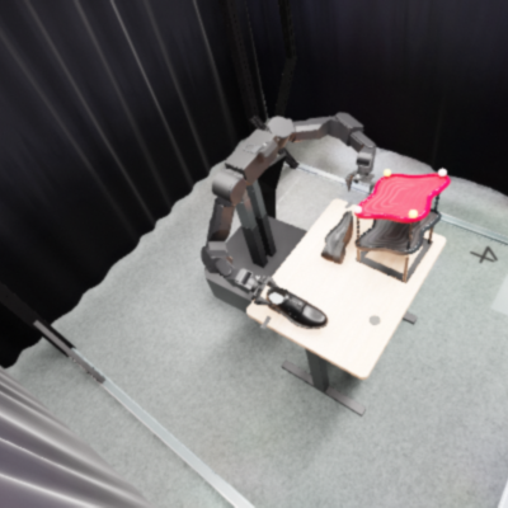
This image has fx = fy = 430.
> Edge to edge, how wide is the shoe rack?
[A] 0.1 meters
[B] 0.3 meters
[B] 0.3 meters
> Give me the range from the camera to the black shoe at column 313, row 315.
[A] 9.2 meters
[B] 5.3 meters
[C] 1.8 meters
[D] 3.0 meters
[C] 1.8 meters
